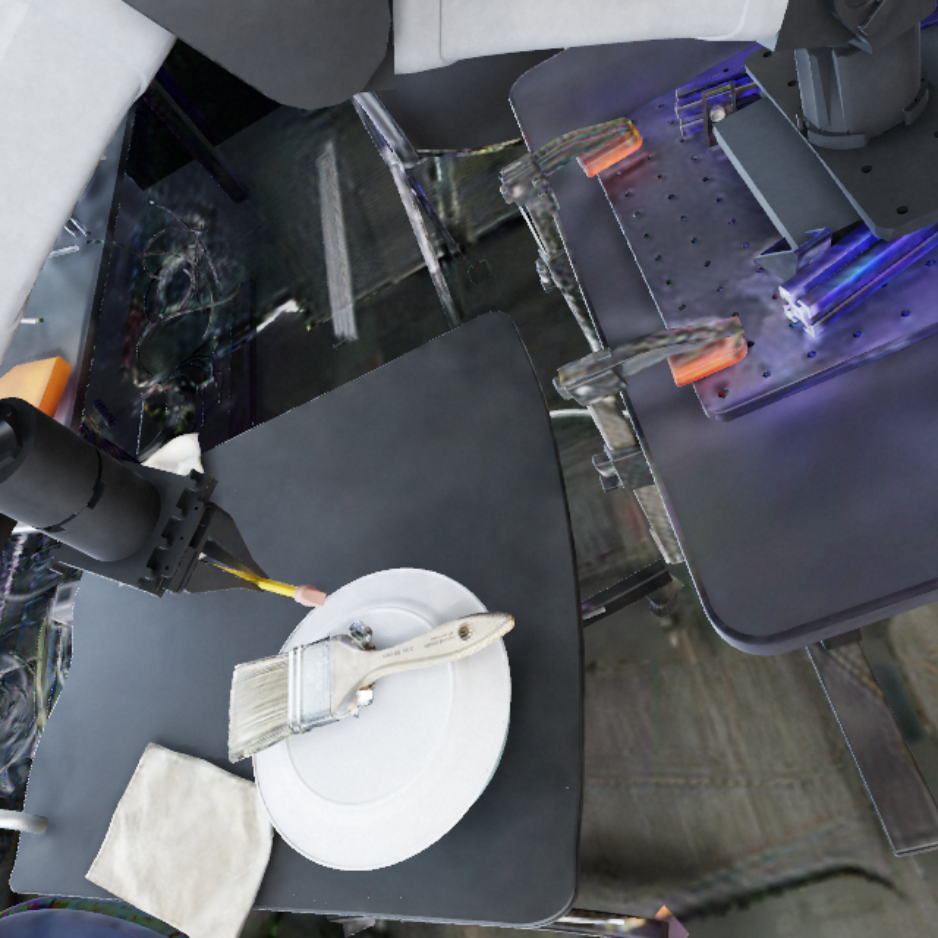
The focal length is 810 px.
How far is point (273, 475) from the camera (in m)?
0.788
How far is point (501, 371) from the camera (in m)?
0.722
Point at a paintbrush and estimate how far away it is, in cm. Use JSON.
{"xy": [282, 710], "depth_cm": 52.5}
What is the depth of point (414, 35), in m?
0.329
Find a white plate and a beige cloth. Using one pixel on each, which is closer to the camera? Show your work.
White plate: pixel (390, 771), depth ≈ 48.3 cm
Beige cloth: pixel (176, 866), depth ≈ 60.4 cm
Comparison: 48.3 < 60.4
Closer: white plate
